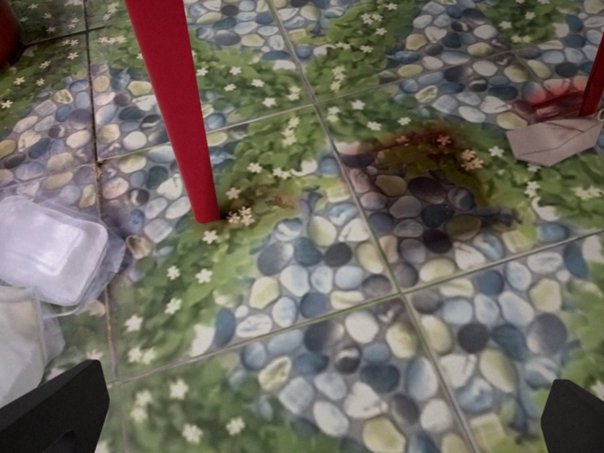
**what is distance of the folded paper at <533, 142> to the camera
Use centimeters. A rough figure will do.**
Around 77 centimeters.

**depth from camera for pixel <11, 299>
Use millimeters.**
598 millimeters or so.

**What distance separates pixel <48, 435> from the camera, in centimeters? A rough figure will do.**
Roughly 9 centimeters.

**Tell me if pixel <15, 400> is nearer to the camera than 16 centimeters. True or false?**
true

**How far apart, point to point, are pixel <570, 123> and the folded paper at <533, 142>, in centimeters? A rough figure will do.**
Just about 8 centimeters.

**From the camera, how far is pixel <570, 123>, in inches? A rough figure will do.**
Maybe 31 inches.

